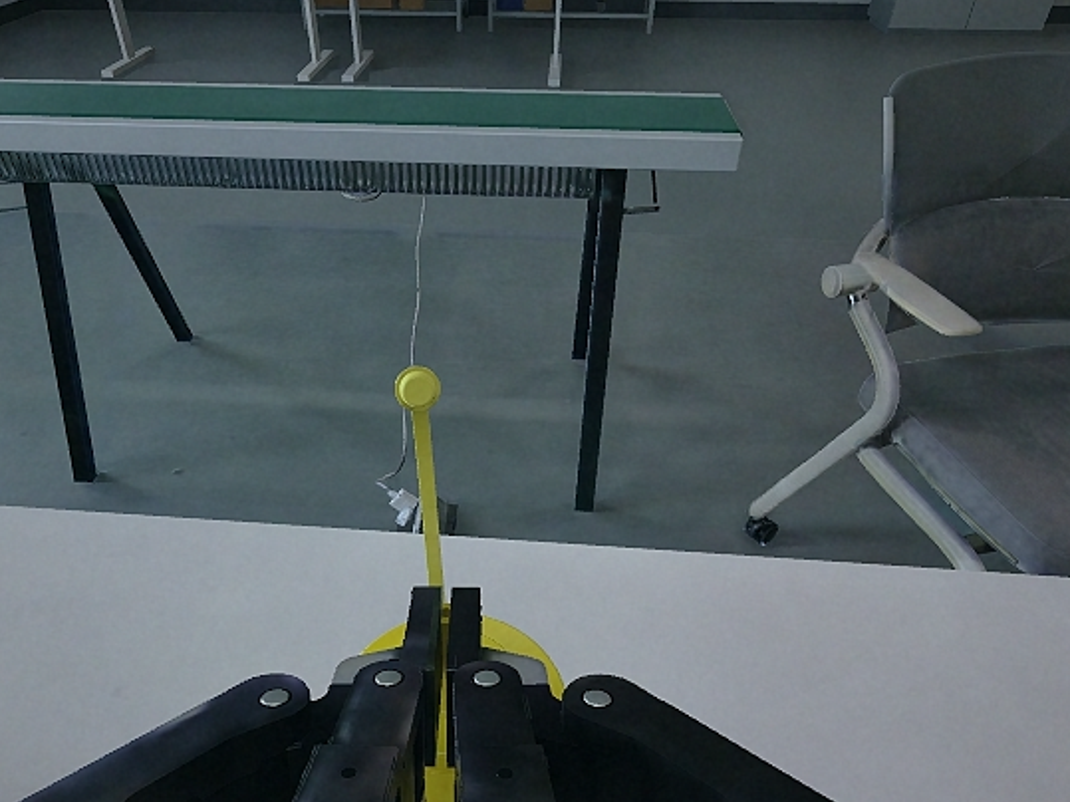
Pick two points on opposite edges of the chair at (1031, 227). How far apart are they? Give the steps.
Real span ≈ 66.7 cm
Edge pixels: (991, 551), (1054, 52)
Span in pixels = √((1054 − 991)² + (551 − 52)²) = 503 px
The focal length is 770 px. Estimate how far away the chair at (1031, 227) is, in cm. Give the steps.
Distance = focal length × real span / span in pixels = 770 × 66.7 / 503 = 102.1 cm
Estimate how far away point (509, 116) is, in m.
1.333
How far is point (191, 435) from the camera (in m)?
1.768
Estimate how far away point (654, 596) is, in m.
0.452
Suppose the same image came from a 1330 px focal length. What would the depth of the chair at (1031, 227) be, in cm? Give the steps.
Distance = focal length × real span / span in pixels = 1330 × 66.7 / 503 = 176.4 cm
